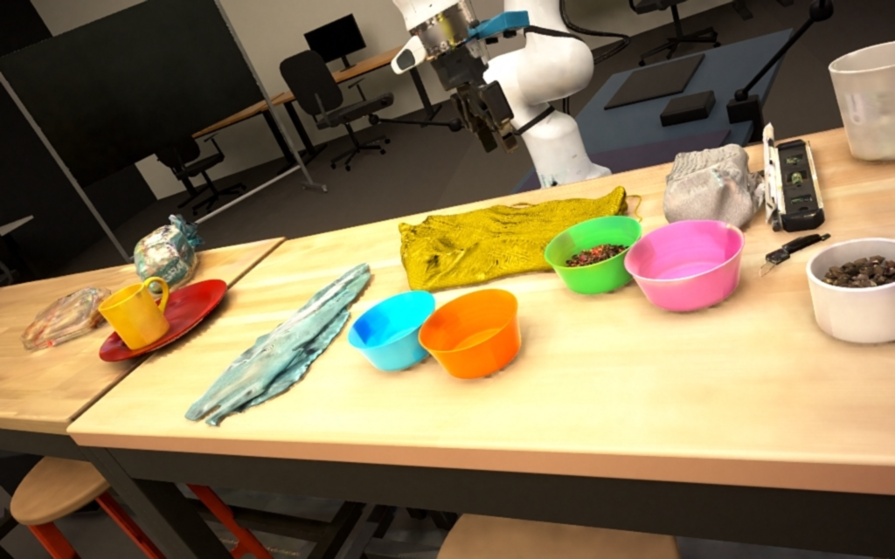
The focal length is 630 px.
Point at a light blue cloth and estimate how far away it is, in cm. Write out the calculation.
Location: (309, 341)
Endpoints: (208, 424), (370, 273)
Span in the image = √((370 − 208)² + (424 − 273)²) = 221 px
True span ≈ 34.4 cm
Depth = focal length × true span / span in the image = 630 × 34.4 / 221 = 98.1 cm
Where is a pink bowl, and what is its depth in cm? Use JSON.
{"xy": [706, 267], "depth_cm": 69.3}
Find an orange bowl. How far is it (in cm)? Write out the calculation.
Location: (474, 346)
Endpoints: (433, 355), (517, 314)
Span in the image = √((517 − 433)² + (355 − 314)²) = 93 px
True span ≈ 10.1 cm
Depth = focal length × true span / span in the image = 630 × 10.1 / 93 = 68.4 cm
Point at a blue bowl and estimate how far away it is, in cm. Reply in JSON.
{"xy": [392, 335], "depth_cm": 83.5}
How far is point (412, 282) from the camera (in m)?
0.921
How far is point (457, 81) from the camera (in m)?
0.889
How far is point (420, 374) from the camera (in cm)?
74.0
